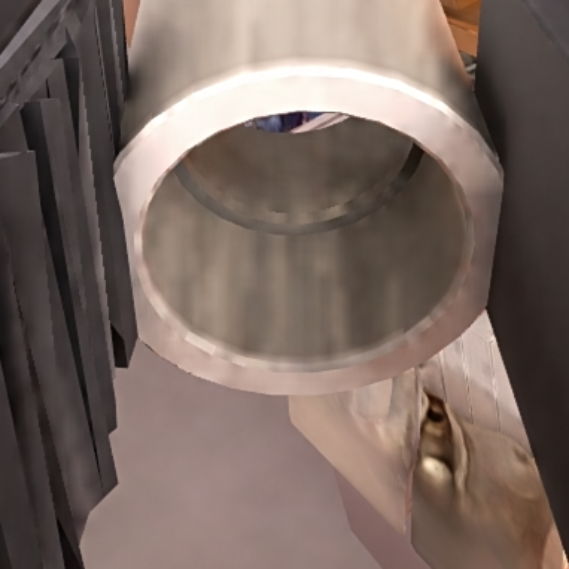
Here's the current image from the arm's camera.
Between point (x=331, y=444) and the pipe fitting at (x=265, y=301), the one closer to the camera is the pipe fitting at (x=265, y=301).
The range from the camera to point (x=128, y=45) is 99.6 cm.
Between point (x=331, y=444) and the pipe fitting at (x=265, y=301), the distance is 55.9 cm.
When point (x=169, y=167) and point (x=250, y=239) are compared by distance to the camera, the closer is point (x=169, y=167).
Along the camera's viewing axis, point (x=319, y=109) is 6.4 cm out.
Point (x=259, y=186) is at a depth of 9.9 cm.
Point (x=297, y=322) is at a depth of 8.5 cm.
